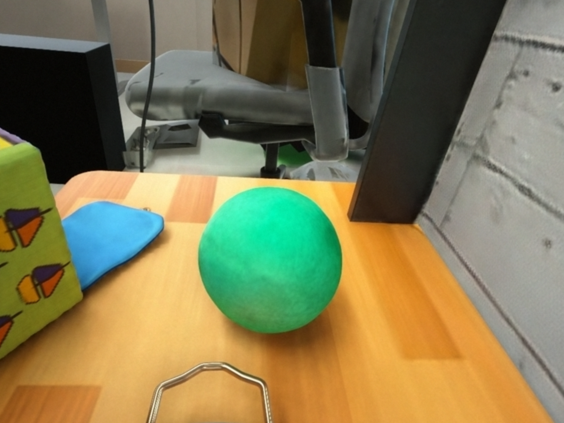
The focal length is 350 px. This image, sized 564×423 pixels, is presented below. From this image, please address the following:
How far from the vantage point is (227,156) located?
66.48 inches

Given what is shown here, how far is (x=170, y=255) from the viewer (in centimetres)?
19.5

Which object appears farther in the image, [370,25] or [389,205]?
[370,25]

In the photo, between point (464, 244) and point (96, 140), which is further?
point (96, 140)

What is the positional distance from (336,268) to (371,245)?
3.66 inches

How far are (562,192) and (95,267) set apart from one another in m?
0.208

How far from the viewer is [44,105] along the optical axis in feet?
3.825

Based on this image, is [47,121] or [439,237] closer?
[439,237]

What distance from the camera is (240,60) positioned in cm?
83.8

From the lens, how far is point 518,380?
0.493 feet

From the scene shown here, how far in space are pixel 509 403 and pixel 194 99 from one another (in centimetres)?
69.3

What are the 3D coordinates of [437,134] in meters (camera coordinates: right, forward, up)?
(0.092, 0.210, 0.046)

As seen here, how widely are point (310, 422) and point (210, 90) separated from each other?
0.692 meters

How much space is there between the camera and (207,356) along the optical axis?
0.475 ft

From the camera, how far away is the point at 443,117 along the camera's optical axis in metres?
0.205

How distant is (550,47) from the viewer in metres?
0.148

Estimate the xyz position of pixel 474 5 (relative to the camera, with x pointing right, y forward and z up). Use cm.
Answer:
(9.4, 17.5, 10.1)

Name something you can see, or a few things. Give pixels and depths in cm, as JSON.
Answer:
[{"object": "green ball", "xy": [252, 245], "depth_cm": 12.4}]
